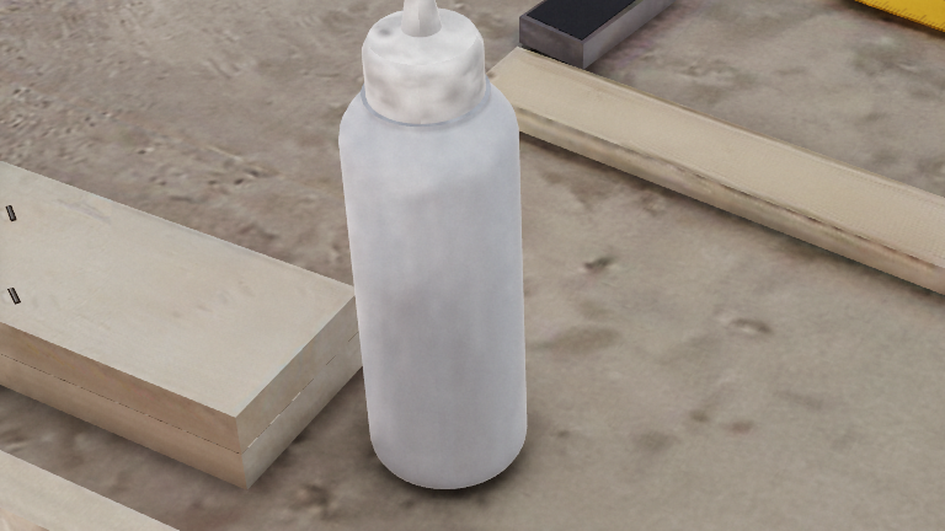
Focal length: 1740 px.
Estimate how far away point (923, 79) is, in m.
0.787
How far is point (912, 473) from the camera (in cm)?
59.7
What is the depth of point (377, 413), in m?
0.584
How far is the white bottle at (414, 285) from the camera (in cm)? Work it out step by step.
Real size ≈ 5.4 cm
Opposite edges: (354, 290), (522, 277)
Apparent size = √((522 - 354)² + (290 - 277)²) = 169 px
Depth = focal length · real size / apparent size = 1740 · 5.4 / 169 = 55.6 cm
